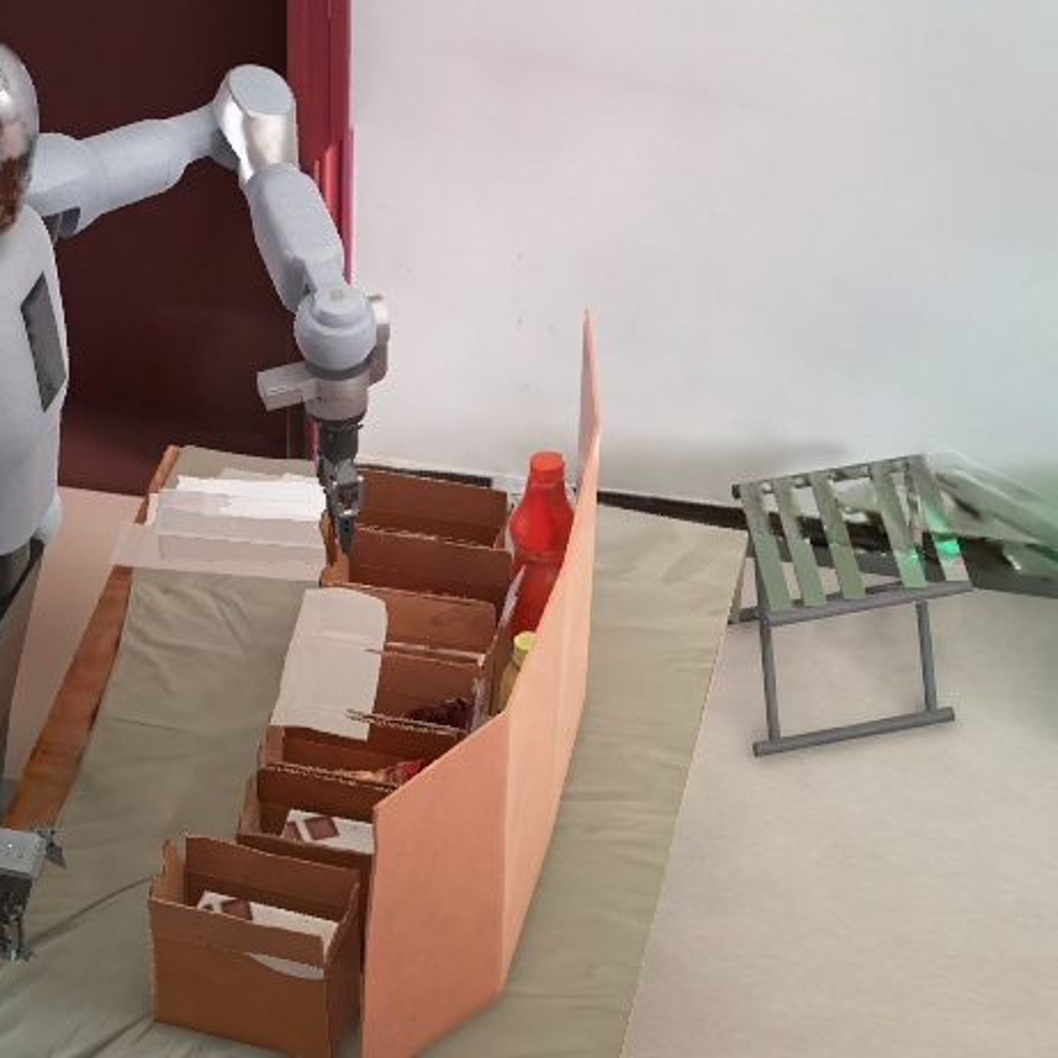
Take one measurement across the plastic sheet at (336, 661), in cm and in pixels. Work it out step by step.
Actual size ≈ 11.1 cm
Opposite edges: (286, 652), (378, 670)
Size in pixels = sqrt((378 - 286)^2 + (670 - 652)^2) = 94 px
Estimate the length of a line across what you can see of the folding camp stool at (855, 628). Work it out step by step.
Actual size ≈ 39.4 cm
Opposite edges: (828, 468), (874, 736)
Size in pixels = sqrt((874 - 828)^2 + (736 - 468)^2) = 272 px
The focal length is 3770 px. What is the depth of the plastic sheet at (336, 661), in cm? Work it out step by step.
Depth = focal length * actual size / size in pixels = 3770 * 11.1 / 94 = 445.2 cm
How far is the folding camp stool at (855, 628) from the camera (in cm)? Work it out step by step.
Depth = focal length * actual size / size in pixels = 3770 * 39.4 / 272 = 546.1 cm
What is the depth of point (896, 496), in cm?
544.8
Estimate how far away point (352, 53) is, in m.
5.392
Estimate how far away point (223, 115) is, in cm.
451.5
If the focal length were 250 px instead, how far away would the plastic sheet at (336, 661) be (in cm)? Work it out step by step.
Depth = focal length * actual size / size in pixels = 250 * 11.1 / 94 = 29.5 cm
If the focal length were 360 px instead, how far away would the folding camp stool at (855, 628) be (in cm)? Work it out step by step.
Depth = focal length * actual size / size in pixels = 360 * 39.4 / 272 = 52.1 cm
